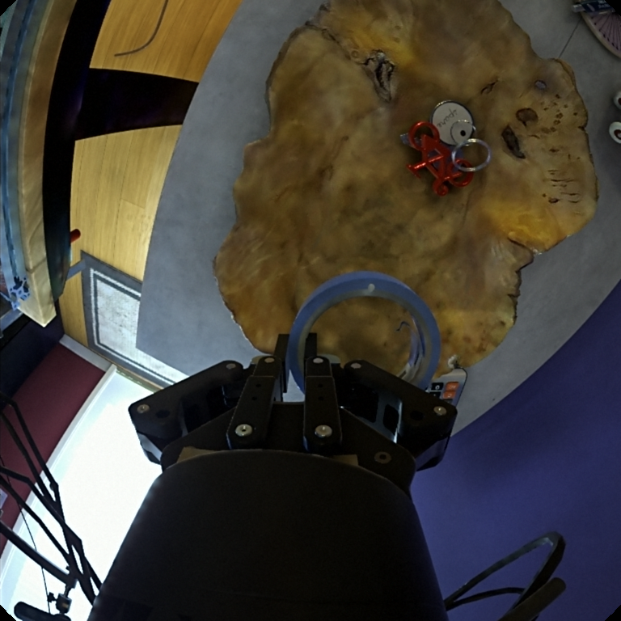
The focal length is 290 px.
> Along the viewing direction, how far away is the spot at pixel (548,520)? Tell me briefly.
About 185 mm.
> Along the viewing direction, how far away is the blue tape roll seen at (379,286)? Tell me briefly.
About 161 mm.
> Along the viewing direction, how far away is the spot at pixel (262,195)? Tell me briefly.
About 177 mm.
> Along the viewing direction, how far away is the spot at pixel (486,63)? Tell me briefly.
About 109 mm.
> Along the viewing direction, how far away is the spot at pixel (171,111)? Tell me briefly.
About 426 mm.
